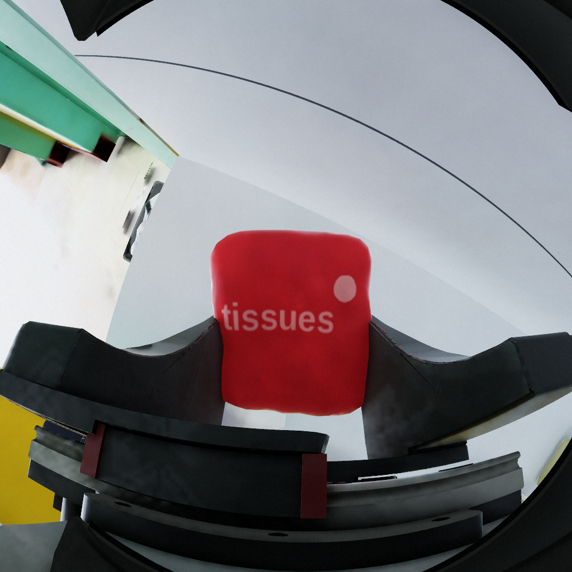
**What's the z-distance of the red pack at [282, 363] from the camera?**
4.6 in

**What's the z-distance of the spot at [424, 399] from the camera?**
2.5 in

**What's the z-distance of the spot at [471, 543] from the camera?**
0.7 in

